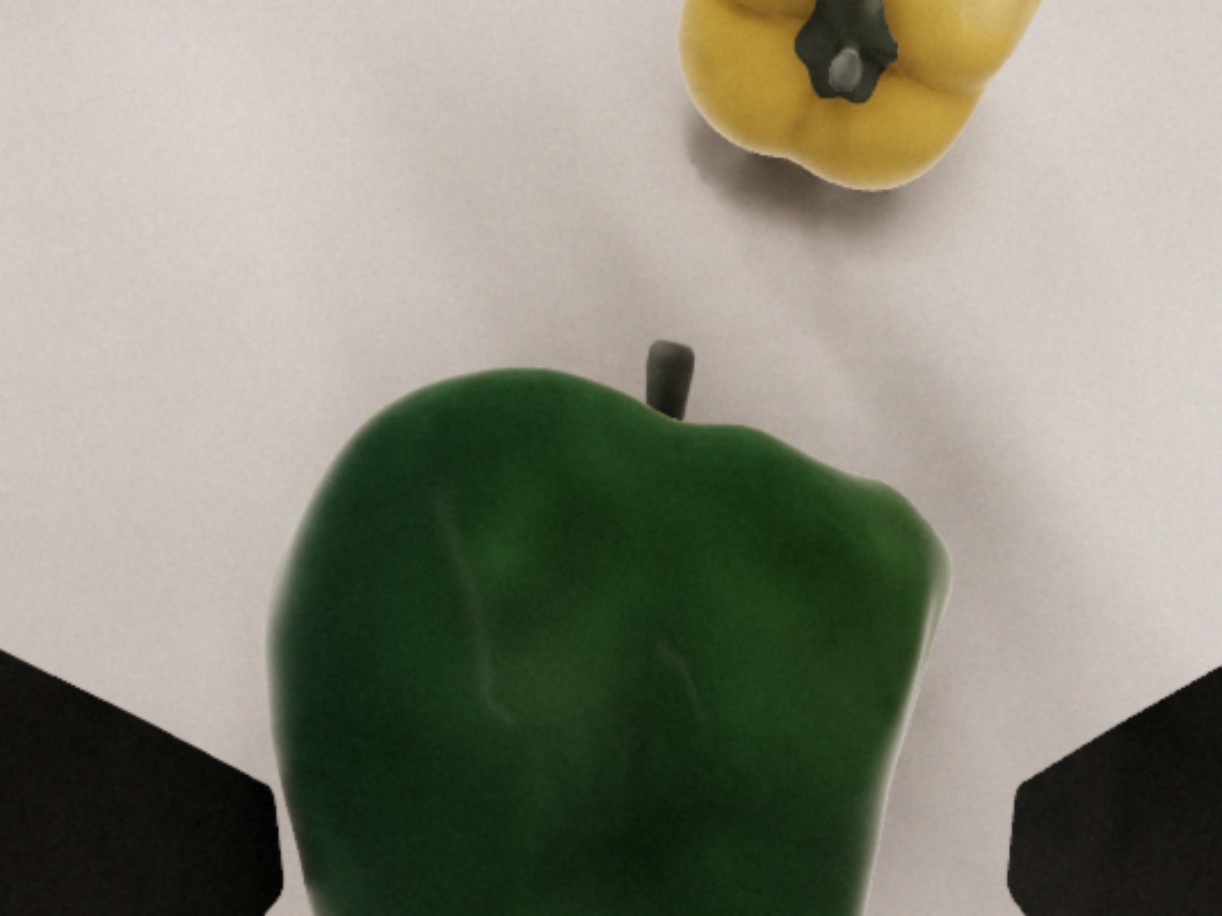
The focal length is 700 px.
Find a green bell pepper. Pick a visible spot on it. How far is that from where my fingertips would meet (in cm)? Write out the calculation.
Where the fingertips would meet: at (645, 837), depth: about 7.1 cm
Green bell pepper: at (576, 823), depth: about 6.4 cm
Ahead = object depth - fingertip depth = 6.4 - 7.1 = -0.7 cm
Right of the fingertips: about -0.6 cm
Down from the fingertips: about -0.3 cm
Total distance = sqrt(ahead^2 + right^2 + down^2) = sqrt((-0.7)^2 + (-0.6)^2 + (-0.3)^2) = 1.0 cm
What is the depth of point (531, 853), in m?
0.06
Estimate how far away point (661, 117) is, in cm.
17.4
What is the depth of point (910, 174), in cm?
14.4
